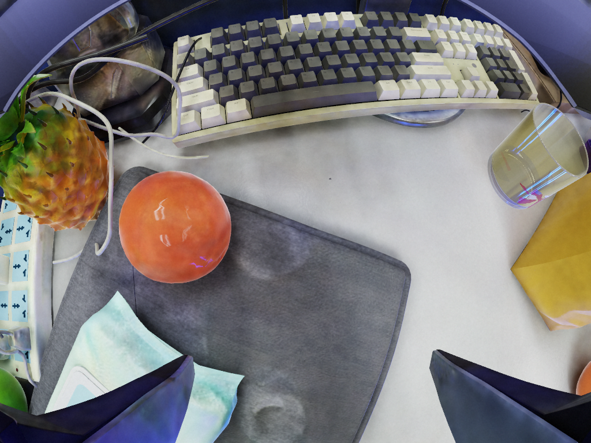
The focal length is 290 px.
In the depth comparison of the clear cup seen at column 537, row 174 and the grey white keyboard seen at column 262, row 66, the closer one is the clear cup.
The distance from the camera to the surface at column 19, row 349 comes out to 0.165 m.
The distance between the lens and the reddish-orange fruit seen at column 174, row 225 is 0.151 m.
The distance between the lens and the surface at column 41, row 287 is 0.208 m.
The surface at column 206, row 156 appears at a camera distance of 0.266 m.
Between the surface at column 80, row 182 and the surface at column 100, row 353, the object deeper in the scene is the surface at column 80, row 182.
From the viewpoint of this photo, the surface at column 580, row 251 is 0.143 m away.
